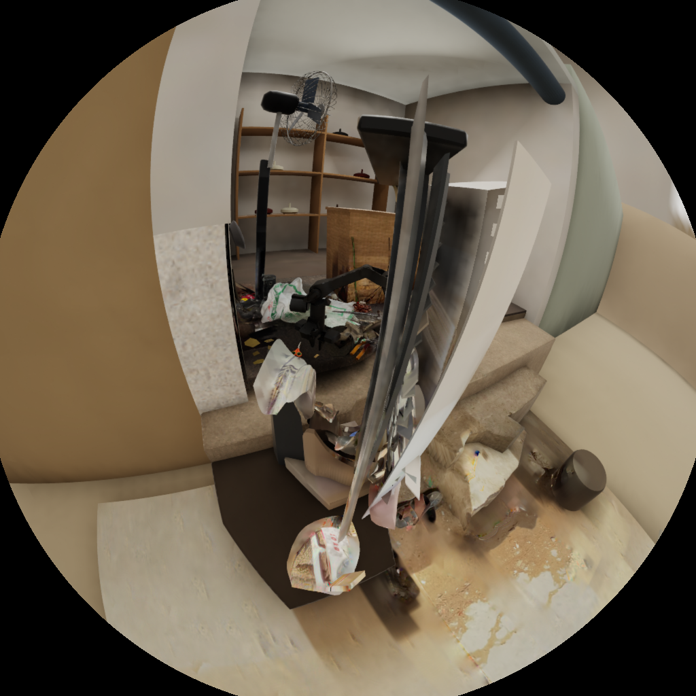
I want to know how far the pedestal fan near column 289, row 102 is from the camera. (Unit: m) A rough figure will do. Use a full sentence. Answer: The camera sees the pedestal fan near column 289, row 102 at a depth of 0.76 m.
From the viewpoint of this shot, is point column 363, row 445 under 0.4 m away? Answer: Yes.
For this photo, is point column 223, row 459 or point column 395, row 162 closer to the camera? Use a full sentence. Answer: Between point column 223, row 459 and point column 395, row 162, the one that comes first in depth is point column 395, row 162.
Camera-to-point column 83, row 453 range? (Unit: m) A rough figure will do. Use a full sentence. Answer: In this image, the depth of point column 83, row 453 is roughly 0.66 m.
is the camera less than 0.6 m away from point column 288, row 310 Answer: No.
